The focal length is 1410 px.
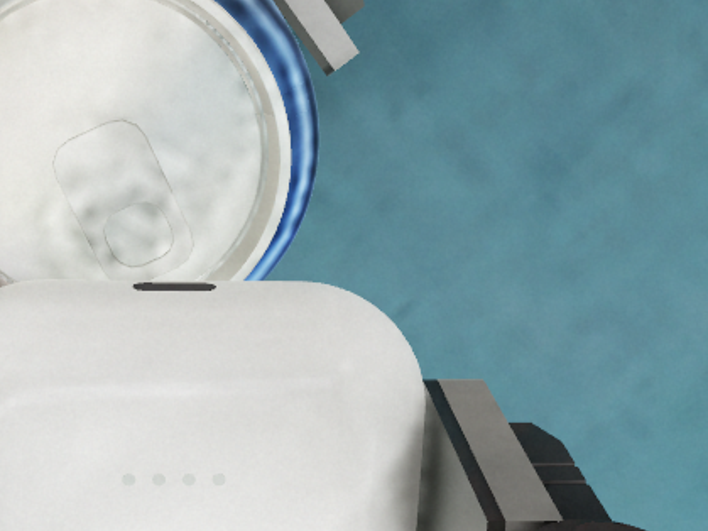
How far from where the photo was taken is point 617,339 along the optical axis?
0.34 m

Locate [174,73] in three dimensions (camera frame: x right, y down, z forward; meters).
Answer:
(-0.025, -0.026, 0.196)

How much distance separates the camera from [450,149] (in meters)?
0.32

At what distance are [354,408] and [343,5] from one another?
11.3 cm

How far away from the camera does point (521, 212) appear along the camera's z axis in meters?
0.33

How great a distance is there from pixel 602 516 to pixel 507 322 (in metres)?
0.20

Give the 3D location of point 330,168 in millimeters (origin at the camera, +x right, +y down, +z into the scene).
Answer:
(-5, -21, 318)

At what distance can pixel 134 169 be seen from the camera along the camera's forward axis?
0.20 m

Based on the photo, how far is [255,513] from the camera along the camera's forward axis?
0.14m

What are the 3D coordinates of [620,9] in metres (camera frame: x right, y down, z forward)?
(0.057, -0.055, 0.316)

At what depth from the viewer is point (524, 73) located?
31.8 cm

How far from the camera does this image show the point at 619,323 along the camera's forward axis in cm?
33.8

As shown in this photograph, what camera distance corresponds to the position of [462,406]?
0.14 meters

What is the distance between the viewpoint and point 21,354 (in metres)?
0.14
